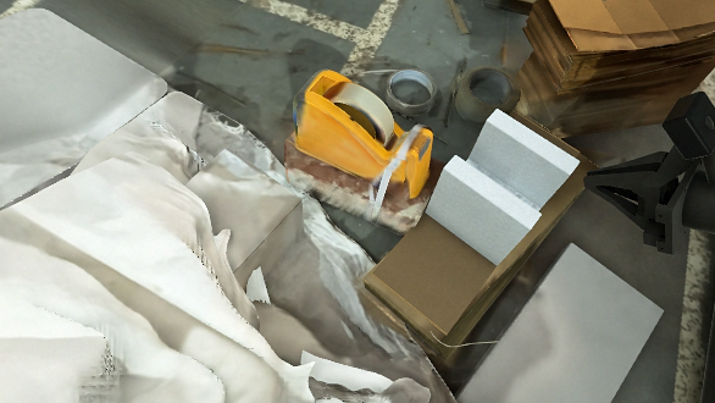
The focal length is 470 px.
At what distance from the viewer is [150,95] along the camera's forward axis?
796 millimetres

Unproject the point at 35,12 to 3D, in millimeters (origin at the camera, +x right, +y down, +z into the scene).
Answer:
(-598, -351, 875)

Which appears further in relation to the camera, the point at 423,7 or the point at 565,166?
the point at 423,7

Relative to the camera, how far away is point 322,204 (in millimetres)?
737

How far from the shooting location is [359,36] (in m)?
0.91

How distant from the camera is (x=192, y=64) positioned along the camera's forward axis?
853 mm

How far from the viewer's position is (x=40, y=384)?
13.96 inches

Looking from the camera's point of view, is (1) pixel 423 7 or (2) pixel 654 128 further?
(1) pixel 423 7

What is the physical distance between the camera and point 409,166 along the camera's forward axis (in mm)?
607

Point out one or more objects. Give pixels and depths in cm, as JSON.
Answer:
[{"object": "yellow tape dispenser", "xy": [350, 154], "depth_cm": 65.3}, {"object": "brown cardboard", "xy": [428, 271], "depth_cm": 65.5}]

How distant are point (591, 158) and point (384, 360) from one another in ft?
1.63

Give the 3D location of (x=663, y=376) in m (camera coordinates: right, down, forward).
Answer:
(0.415, 0.238, 0.646)

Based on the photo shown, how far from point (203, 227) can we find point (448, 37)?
620 millimetres

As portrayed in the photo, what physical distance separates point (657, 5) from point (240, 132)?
0.64 m

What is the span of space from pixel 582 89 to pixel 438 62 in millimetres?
274

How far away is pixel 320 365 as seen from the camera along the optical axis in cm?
58.0

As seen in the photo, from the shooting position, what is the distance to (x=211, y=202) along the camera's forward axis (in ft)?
1.94

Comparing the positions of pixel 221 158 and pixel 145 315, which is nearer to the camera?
pixel 145 315
